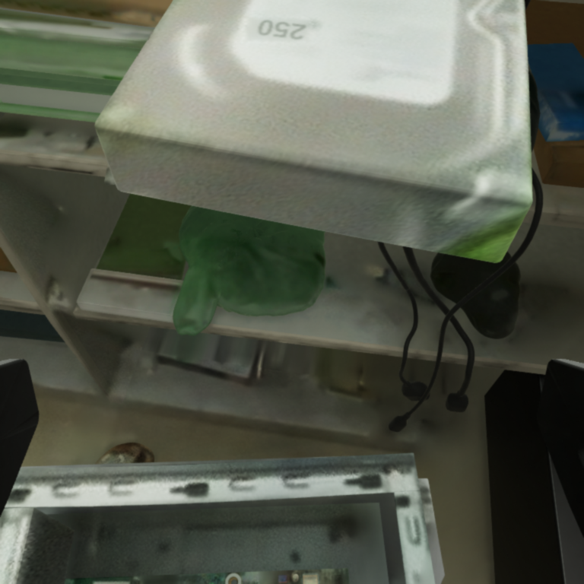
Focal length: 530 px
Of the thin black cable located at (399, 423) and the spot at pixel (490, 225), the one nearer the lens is the spot at pixel (490, 225).
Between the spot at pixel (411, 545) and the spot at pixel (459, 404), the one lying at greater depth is the spot at pixel (459, 404).
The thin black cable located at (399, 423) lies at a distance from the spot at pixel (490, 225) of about 74.3 centimetres.
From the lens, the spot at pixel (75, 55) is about 38.0 centimetres away.
